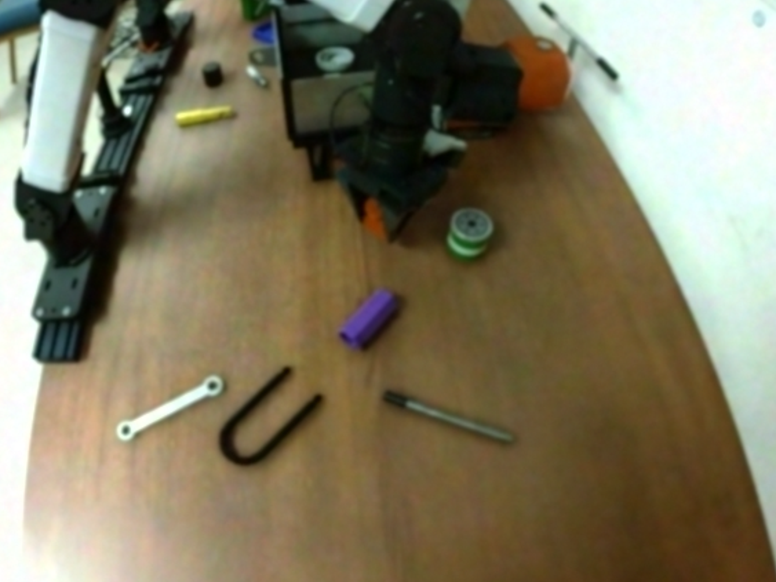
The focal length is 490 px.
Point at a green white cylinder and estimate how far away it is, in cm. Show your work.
Location: (467, 242)
Edge pixels: (460, 258), (476, 209)
Span in the image = sqrt((476 - 460)^2 + (258 - 209)^2) = 52 px
Real span ≈ 6.0 cm
Distance = focal length * real span / span in the image = 490 * 6.0 / 52 = 56.5 cm
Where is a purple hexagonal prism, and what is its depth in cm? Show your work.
Location: (354, 331)
Edge pixels: (345, 343), (390, 295)
Span in the image = sqrt((390 - 345)^2 + (343 - 295)^2) = 66 px
Real span ≈ 6.8 cm
Distance = focal length * real span / span in the image = 490 * 6.8 / 66 = 50.5 cm
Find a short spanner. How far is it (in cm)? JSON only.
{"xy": [185, 400], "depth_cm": 44.4}
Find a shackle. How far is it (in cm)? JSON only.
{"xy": [223, 429], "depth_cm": 42.9}
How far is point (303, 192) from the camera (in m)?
0.620
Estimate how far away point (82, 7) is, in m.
0.250
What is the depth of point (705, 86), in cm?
47.7
